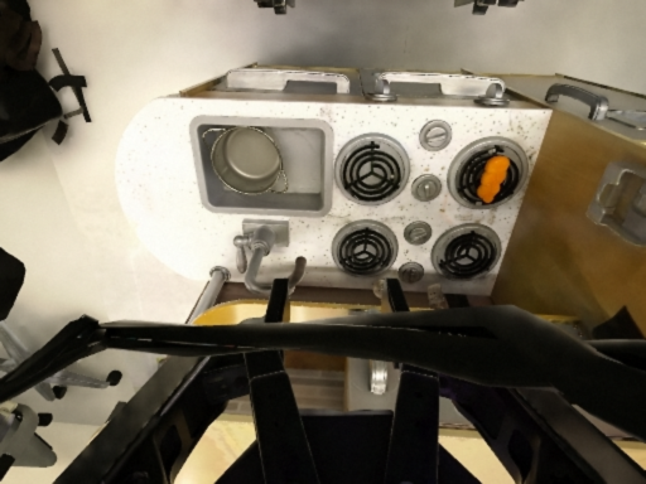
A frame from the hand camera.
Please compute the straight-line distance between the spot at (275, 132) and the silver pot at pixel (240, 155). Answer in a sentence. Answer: I'd say 8.7 centimeters.
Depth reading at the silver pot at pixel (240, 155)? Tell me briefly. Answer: Somewhere near 72.5 centimeters.
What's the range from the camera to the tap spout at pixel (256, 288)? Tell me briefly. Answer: About 56.9 centimeters from the camera.
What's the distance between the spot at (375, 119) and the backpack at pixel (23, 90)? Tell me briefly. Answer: approx 104.9 centimeters
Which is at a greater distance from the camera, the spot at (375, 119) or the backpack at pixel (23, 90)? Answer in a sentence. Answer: My answer is the backpack at pixel (23, 90).
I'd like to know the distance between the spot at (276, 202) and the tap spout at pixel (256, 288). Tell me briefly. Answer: Just about 21.9 centimeters.
